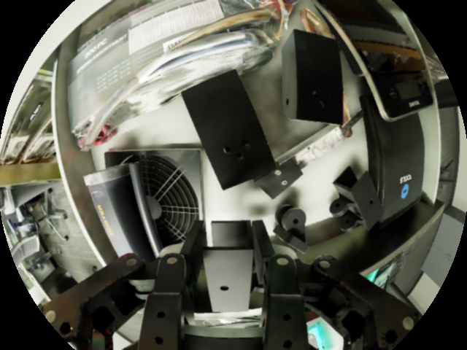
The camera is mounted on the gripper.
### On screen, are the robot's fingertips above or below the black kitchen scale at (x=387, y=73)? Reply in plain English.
In the camera image, the robot's fingertips are below the black kitchen scale at (x=387, y=73).

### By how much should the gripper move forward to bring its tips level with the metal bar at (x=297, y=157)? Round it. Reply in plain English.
The forward offset of the metal bar at (x=297, y=157) from the gripper's fingertips along the approach axis is 5 centimetres.

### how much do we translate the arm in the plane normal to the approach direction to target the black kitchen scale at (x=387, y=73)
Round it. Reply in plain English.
Lining up the fingers on the black kitchen scale at (x=387, y=73) means moving them 18 centimetres right and 15 centimetres up.

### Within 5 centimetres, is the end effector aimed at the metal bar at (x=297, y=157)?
No

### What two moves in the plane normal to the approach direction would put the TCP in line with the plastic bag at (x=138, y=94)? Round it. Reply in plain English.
Lining up the fingers on the plastic bag at (x=138, y=94) means moving them 8 centimetres left and 11 centimetres up.

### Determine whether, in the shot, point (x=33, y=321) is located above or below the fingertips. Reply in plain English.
Point (x=33, y=321) appears below the fingertips in the shot.

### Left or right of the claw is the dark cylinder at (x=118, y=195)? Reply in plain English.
In this image, the dark cylinder at (x=118, y=195) sits on the gripper's left.

